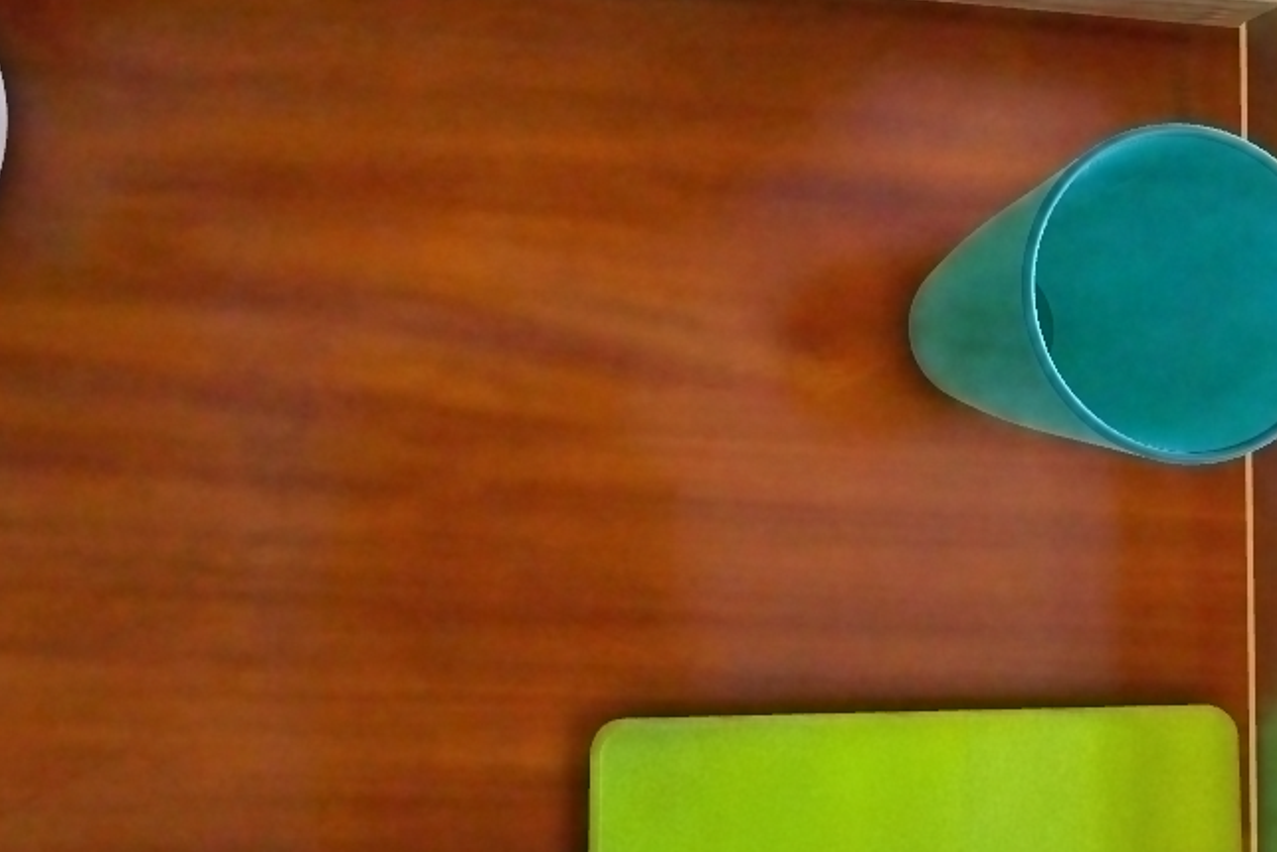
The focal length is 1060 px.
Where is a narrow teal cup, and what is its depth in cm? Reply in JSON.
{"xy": [1173, 252], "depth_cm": 14.7}
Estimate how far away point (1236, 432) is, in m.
0.13
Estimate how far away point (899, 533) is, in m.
0.17
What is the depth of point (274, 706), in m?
0.16
